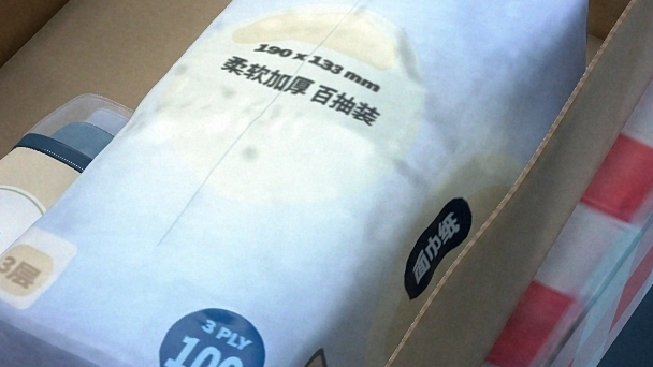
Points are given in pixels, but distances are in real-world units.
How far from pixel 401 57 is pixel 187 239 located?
0.306ft

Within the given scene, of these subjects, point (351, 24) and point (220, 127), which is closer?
point (220, 127)

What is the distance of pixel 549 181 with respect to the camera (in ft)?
1.247

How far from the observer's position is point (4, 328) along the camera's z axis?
0.338 meters

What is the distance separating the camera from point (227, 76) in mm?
384

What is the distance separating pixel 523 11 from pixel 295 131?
0.093 meters

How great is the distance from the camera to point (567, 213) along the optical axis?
17.75 inches

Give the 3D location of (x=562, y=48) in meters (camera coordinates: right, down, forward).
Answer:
(0.079, -0.045, 0.401)

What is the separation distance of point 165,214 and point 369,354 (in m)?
0.074

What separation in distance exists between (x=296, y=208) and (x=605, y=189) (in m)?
0.168

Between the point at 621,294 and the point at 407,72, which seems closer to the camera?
the point at 407,72

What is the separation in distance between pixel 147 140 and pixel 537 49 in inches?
5.09

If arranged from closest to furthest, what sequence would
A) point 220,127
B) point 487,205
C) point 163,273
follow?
point 163,273
point 220,127
point 487,205

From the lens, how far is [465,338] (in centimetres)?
37.3

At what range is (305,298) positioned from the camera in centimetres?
33.4

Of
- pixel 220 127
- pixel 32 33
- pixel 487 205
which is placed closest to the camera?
pixel 220 127

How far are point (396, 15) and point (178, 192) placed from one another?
0.097 m

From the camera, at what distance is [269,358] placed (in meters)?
0.321

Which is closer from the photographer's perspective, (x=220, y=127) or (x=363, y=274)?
(x=363, y=274)

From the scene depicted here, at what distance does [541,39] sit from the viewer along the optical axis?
0.394 m

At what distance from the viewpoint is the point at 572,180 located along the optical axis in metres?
0.427

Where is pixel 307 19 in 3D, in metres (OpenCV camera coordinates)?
(-0.006, -0.054, 0.398)

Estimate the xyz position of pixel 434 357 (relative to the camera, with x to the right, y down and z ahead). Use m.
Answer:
(0.031, 0.050, 0.347)
